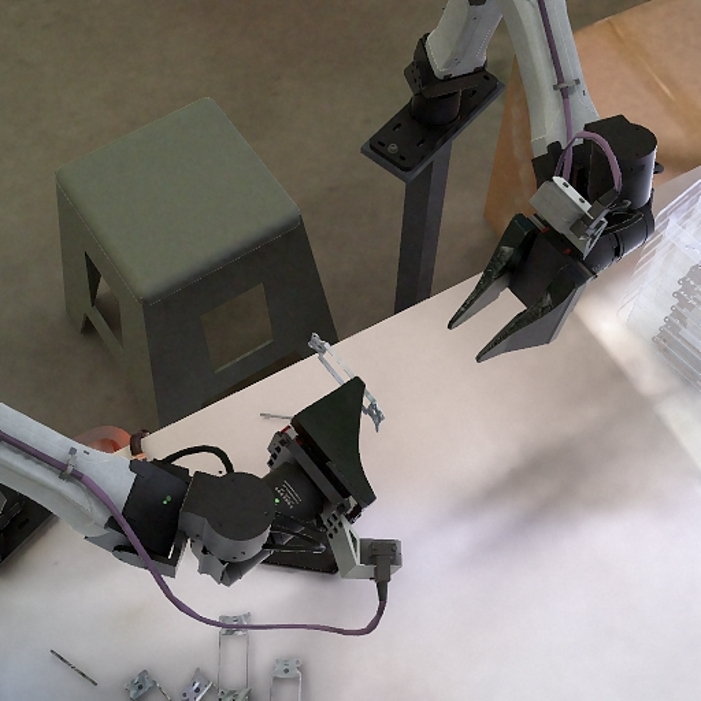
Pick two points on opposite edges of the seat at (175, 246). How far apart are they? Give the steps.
Actual size ~ 46.1 cm
Edges: (122, 137), (241, 380)
Apparent size = sqrt((241 - 122)**2 + (380 - 137)**2) = 271 px
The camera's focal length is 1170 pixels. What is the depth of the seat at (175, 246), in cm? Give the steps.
Distance = focal length * actual size / apparent size = 1170 * 46.1 / 271 = 199.0 cm
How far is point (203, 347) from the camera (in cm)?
192.9
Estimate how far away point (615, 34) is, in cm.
200.6
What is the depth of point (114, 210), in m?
1.82
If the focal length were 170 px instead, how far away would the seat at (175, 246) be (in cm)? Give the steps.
Distance = focal length * actual size / apparent size = 170 * 46.1 / 271 = 28.9 cm
